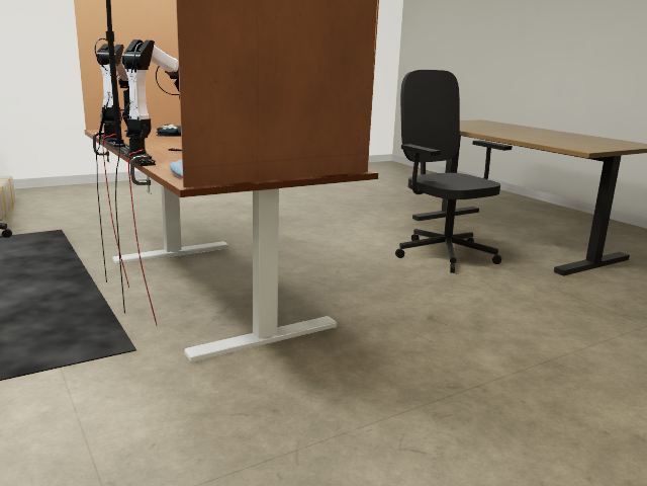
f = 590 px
Need depth of the spot at (30, 266) from the camera. Give it in feet.
10.6 feet
Depth ordering question: the spot at (426, 440) in front of the spot at (100, 368) relative to the camera?
yes
Find the depth of the spot at (377, 339). Give it in feet.
8.4 feet
I want to know how far the spot at (366, 45) is from the camera. Give it in feet.
7.2 feet
Camera distance of the spot at (525, 381)? Give it in feet.
7.5 feet
is the spot at (118, 39) closer than 4.4 feet to the camera
no
